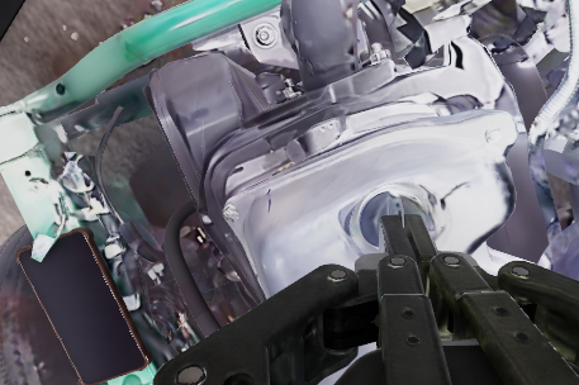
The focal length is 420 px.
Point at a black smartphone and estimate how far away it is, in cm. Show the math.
Pixel: (104, 343)
Endpoints: (51, 324), (119, 291)
Size in pixels = √((119 − 51)² + (324 − 291)²) = 76 px
True size ≈ 7.6 cm
Depth = focal length × true size ÷ size in pixels = 420 × 7.6 ÷ 76 = 42.0 cm
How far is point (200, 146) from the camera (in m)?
0.29
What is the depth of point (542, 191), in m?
0.24
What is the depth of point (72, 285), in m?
0.41
